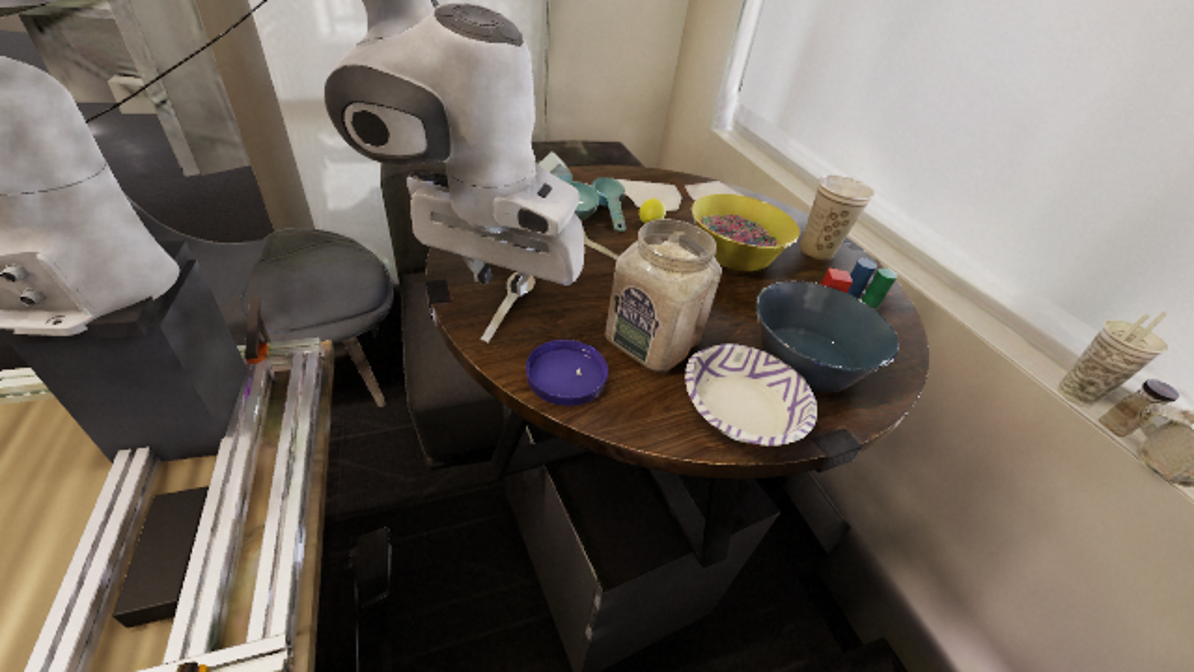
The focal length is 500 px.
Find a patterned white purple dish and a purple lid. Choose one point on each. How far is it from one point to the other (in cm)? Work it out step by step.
Patterned white purple dish: pixel (750, 400), depth ≈ 59.9 cm
Purple lid: pixel (566, 383), depth ≈ 58.1 cm
Gap across the image ≈ 21.9 cm
Depth gap = 59.9 − 58.1 = 1.8 cm
Straight-line distance = √(gap across the image² + depth gap²) = √(21.9² + 1.8²) = 22.0 cm
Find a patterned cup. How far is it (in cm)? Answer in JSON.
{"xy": [1094, 376], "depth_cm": 90.8}
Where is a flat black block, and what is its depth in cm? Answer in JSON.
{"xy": [181, 519], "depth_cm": 62.3}
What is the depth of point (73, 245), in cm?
51.5
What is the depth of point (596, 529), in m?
0.938
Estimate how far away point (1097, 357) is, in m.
0.895
